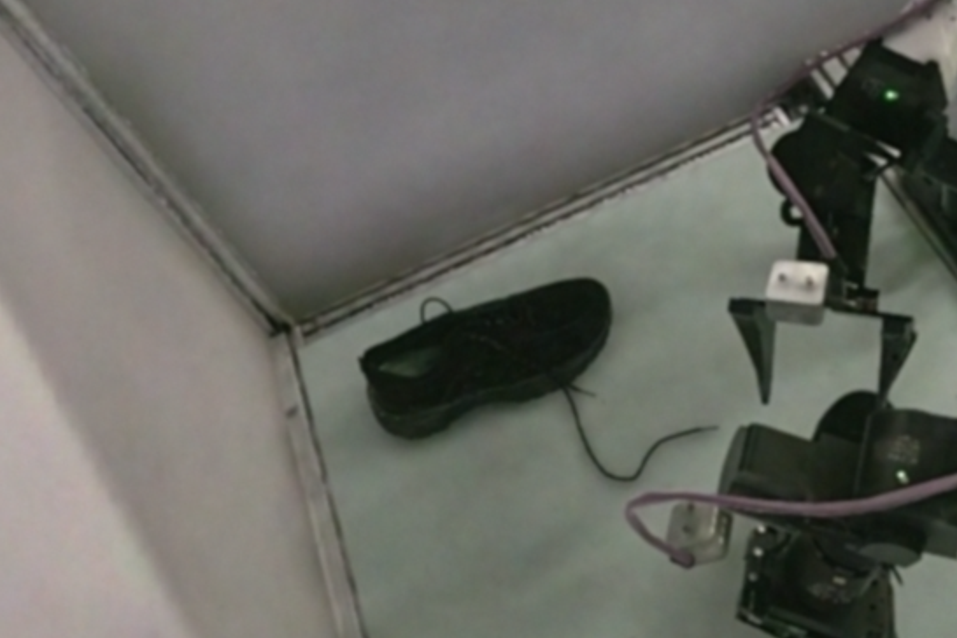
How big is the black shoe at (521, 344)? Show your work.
Real size ≈ 27.3 cm
Endpoints: (368, 398), (613, 312)
Apparent size = √((613 - 368)² + (398 - 312)²) = 260 px
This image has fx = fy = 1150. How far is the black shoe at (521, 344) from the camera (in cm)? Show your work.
Depth = focal length × real size / apparent size = 1150 × 27.3 / 260 = 120.8 cm
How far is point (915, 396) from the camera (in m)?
1.17
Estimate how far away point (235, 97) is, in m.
1.15
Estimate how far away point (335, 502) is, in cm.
122.3
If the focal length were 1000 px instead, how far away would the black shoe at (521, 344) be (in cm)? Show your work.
Depth = focal length × real size / apparent size = 1000 × 27.3 / 260 = 105.0 cm
